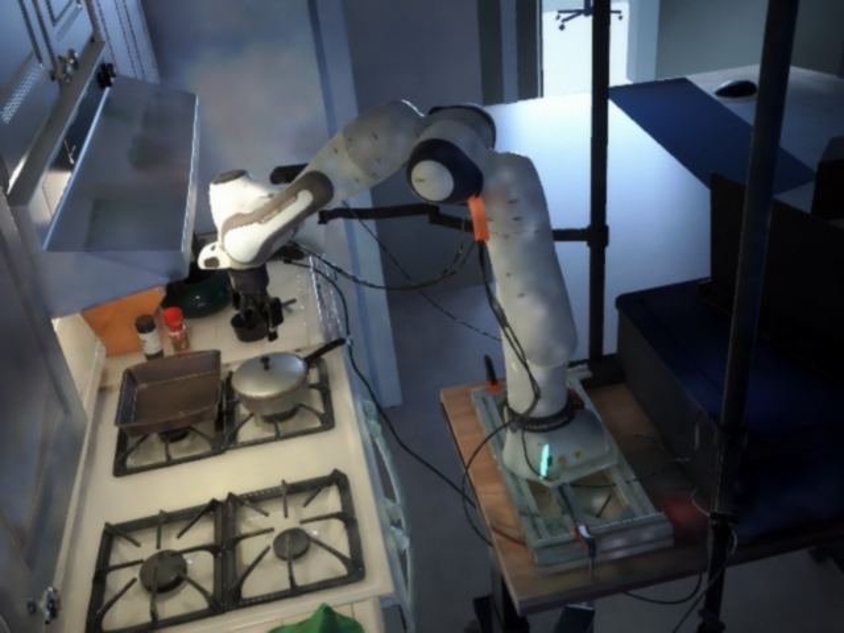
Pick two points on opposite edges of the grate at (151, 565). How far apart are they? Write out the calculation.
Actual size: about 23.5 cm
Edge pixels: (95, 566), (224, 565)
Size in the image = sqrt((224 - 95)^2 + (566 - 565)^2) = 129 px
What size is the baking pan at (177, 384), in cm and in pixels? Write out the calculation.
Actual size: about 21.6 cm
Edge pixels: (117, 403), (220, 382)
Size in the image = sqrt((220 - 117)^2 + (403 - 382)^2) = 105 px
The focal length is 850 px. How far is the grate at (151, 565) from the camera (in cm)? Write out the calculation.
Distance from the camera = focal length * actual size / size in the image = 850 * 23.5 / 129 = 154.8 cm
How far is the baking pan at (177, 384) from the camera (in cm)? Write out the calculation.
Distance from the camera = focal length * actual size / size in the image = 850 * 21.6 / 105 = 174.9 cm
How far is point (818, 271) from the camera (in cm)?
150.2
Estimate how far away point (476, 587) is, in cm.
250.5
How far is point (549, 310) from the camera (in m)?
1.389
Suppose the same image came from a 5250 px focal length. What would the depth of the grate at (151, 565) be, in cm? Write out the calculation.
Distance from the camera = focal length * actual size / size in the image = 5250 * 23.5 / 129 = 956.4 cm
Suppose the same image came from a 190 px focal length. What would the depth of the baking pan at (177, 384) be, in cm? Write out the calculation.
Distance from the camera = focal length * actual size / size in the image = 190 * 21.6 / 105 = 39.1 cm
